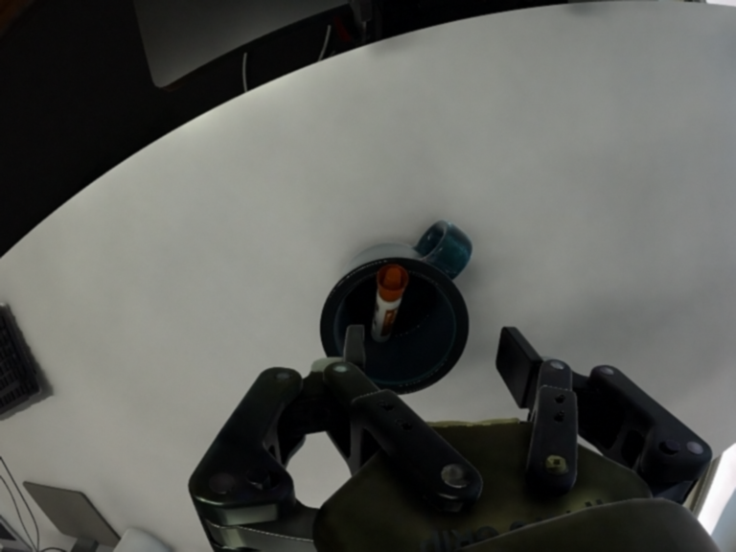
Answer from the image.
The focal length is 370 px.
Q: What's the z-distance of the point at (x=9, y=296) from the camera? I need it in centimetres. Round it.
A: About 35 cm
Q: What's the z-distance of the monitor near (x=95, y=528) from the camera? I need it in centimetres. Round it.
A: About 47 cm
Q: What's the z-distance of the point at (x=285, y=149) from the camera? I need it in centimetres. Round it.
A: About 31 cm
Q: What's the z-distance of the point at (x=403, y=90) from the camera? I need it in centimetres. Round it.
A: About 29 cm
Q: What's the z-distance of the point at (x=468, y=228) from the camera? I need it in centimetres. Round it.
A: About 32 cm
